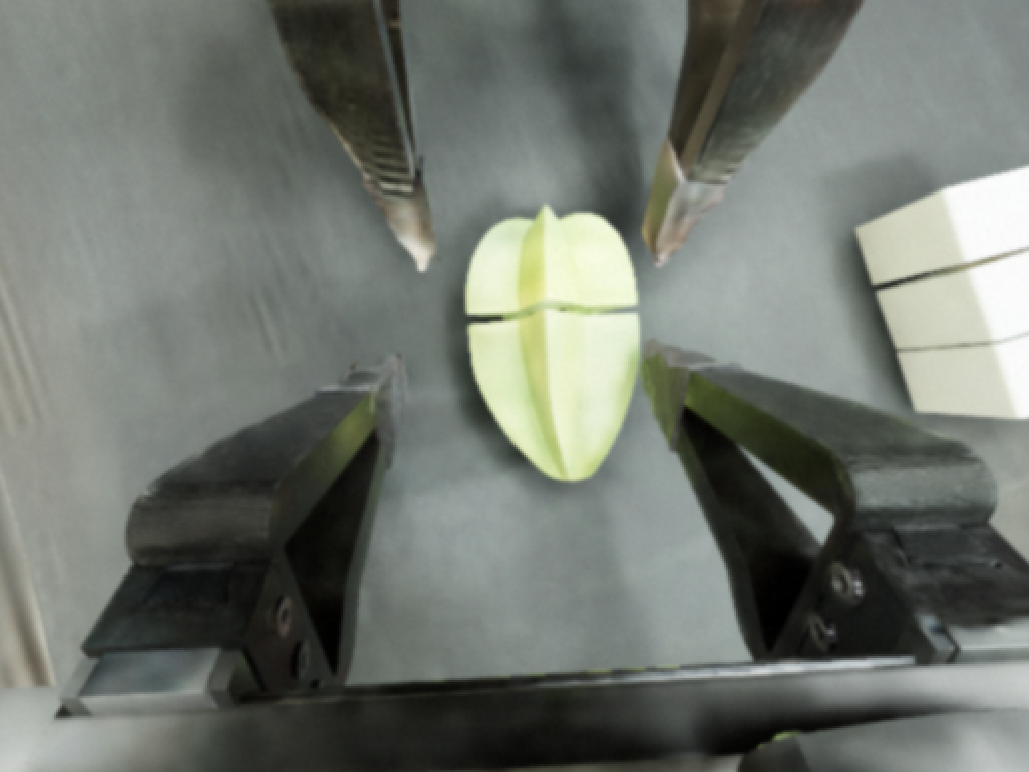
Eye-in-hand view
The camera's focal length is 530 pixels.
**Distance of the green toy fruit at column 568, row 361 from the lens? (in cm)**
I'd say 14.3 centimeters.

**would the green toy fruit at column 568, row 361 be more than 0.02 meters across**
yes

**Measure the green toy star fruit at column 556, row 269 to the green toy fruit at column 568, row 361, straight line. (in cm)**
Around 2.5 centimeters, point to point.

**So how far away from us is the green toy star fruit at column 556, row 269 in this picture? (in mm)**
About 142 millimeters.

